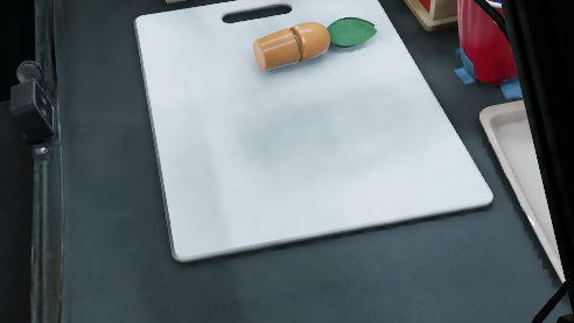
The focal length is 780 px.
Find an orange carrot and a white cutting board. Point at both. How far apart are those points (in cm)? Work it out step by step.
Orange carrot: at (345, 33), depth: about 81.5 cm
White cutting board: at (331, 175), depth: about 69.8 cm
Difference across the image: about 14.6 cm
Depth difference = 81.5 - 69.8 = 11.7 cm
Straight-line distance = sqrt(difference across the image^2 + depth difference^2) = sqrt(14.6^2 + 11.7^2) = 18.7 cm
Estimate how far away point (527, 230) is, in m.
0.639
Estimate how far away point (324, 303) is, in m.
0.610
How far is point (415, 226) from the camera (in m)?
0.654
